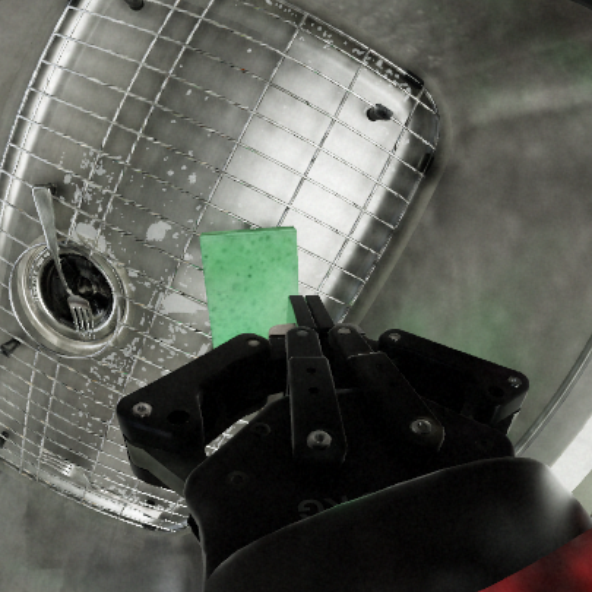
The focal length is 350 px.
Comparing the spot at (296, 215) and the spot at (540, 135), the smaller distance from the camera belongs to the spot at (540, 135).
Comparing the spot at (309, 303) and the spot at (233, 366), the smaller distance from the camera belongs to the spot at (233, 366).
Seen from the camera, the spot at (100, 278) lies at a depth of 33.1 centimetres.
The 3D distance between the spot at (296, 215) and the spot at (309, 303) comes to 16.4 centimetres.
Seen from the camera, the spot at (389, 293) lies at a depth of 29.5 centimetres.
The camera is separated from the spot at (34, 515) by 32.7 centimetres.
